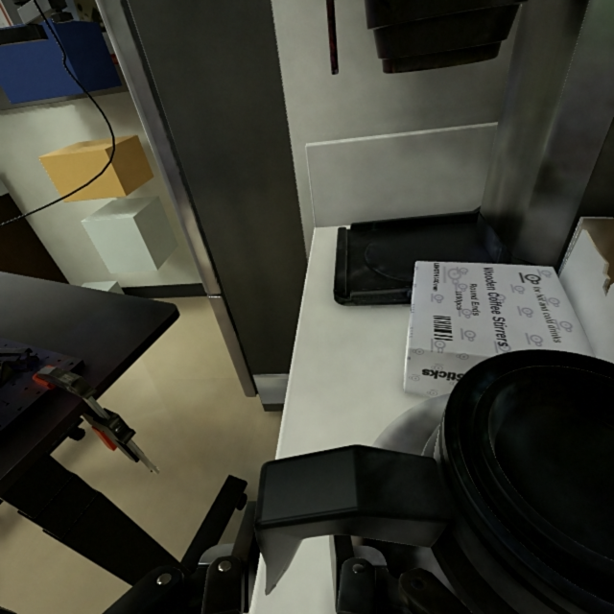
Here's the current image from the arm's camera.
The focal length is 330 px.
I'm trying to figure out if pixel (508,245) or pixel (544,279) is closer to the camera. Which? pixel (544,279)
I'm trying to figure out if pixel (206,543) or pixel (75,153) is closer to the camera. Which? pixel (206,543)
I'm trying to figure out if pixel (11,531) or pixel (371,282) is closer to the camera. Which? pixel (371,282)
